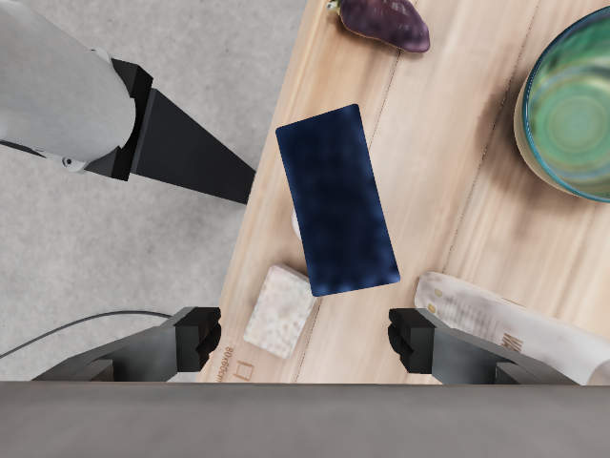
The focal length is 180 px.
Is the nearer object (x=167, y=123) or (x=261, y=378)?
(x=261, y=378)

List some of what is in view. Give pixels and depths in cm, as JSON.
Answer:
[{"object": "off-white sponge", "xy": [279, 321], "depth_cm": 25.3}, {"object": "dark rectangular block", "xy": [331, 200], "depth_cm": 12.8}]

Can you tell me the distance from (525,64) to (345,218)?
35.8 centimetres

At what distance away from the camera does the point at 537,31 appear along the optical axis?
0.24m

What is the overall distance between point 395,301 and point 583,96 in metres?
0.35

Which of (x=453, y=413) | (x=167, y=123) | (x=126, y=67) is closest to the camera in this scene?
(x=453, y=413)

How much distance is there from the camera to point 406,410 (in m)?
0.03

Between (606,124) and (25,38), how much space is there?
660 millimetres

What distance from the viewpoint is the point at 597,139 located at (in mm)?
230

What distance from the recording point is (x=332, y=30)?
264mm

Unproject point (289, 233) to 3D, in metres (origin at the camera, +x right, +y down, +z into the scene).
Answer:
(-0.024, 0.006, 0.275)

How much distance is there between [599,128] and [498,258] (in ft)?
0.65

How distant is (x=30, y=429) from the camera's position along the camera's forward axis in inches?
1.03

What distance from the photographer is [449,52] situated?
0.25 m

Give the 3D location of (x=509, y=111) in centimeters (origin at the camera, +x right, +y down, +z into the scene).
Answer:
(27.5, -15.8, 24.6)

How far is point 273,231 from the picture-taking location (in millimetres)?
278

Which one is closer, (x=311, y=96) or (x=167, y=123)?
(x=311, y=96)

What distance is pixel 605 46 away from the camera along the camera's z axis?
0.21m
